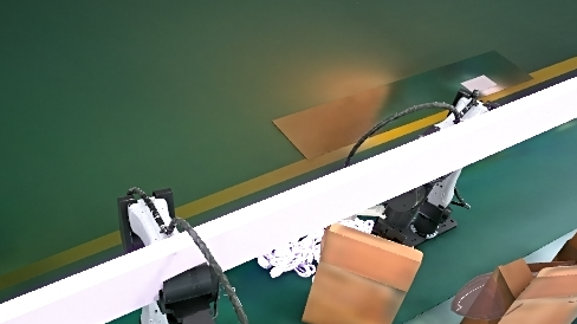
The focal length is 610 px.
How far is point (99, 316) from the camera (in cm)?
79.6
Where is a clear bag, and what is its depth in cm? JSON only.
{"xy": [483, 304], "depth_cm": 132.3}
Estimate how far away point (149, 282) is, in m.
0.804
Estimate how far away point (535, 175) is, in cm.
186.4
